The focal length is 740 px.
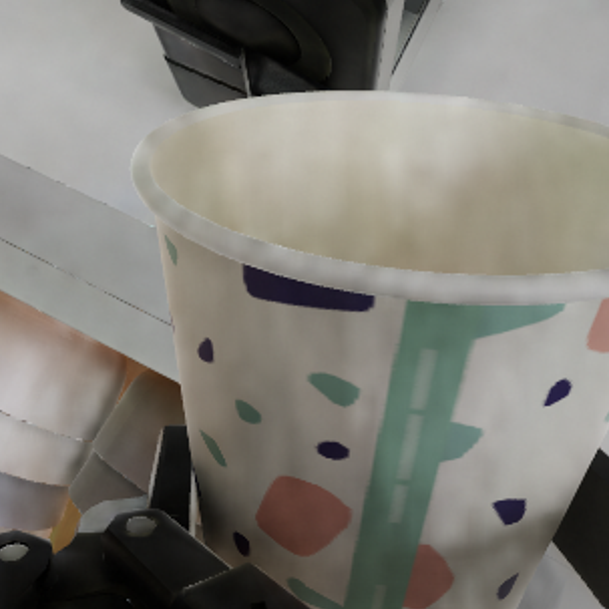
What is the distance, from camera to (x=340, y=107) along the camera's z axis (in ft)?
0.510

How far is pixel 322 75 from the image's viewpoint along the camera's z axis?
477mm

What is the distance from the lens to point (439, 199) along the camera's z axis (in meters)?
0.162

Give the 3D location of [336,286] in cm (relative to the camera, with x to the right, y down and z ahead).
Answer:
(0.3, -0.2, 8.3)

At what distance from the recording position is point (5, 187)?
0.970ft

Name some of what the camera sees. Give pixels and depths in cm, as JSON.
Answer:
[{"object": "white speckled paper cup", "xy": [382, 396], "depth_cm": 9.3}]

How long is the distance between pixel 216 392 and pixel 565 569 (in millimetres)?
266

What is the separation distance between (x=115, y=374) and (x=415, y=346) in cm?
42.4

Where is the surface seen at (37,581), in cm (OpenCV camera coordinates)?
(-3.7, 3.8, 9.7)

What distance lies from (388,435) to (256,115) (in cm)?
7.7

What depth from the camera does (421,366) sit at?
9.0cm

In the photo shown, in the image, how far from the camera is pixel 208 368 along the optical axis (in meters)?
0.108

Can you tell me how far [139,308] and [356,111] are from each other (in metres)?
0.151

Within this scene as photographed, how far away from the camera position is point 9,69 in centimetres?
69.7

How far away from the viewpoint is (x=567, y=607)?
0.299 meters
